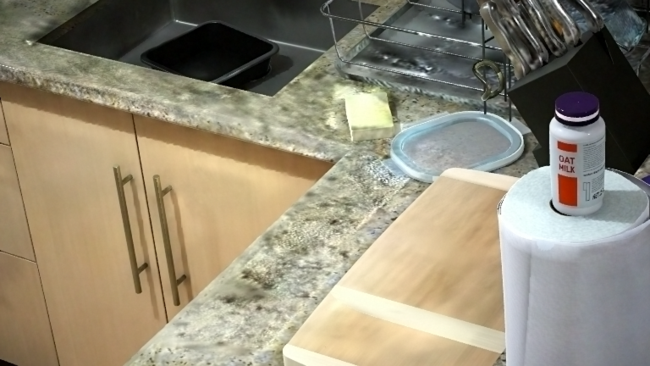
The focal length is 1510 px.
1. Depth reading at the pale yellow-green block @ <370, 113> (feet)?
7.5
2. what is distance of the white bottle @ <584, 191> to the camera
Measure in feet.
4.4
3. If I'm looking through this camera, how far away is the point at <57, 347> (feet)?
9.8
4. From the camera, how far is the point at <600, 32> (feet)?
6.6
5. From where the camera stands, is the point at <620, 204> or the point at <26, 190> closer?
point at <620, 204>
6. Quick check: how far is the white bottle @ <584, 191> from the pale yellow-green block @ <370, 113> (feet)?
3.2
